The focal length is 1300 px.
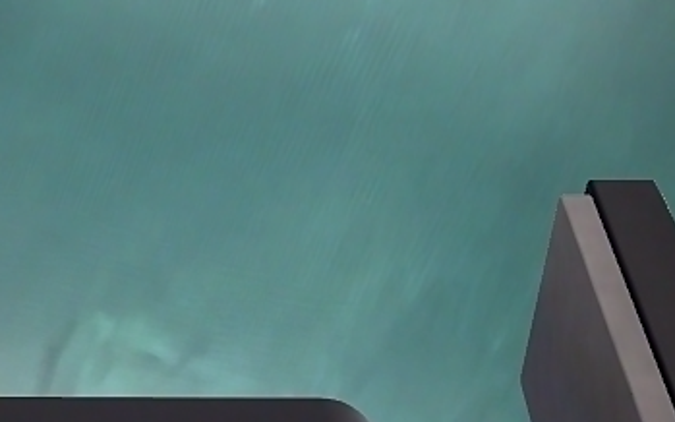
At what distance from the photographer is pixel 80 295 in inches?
19.57

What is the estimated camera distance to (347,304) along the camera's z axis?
0.522 meters

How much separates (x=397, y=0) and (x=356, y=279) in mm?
124

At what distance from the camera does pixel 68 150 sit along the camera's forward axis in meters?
0.510

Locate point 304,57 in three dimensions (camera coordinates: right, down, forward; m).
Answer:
(-0.014, -0.064, 0.544)

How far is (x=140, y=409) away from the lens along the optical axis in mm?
60

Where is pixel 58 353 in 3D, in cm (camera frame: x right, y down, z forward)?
(-10.6, 5.4, 49.0)

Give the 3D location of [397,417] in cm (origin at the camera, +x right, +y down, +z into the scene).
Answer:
(2.3, 8.0, 51.5)

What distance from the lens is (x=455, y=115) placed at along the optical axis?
1.817 feet

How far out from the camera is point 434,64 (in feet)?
1.829

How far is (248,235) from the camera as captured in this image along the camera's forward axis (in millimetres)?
519

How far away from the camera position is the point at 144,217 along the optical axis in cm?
51.1

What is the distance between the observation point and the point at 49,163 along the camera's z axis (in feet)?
1.664
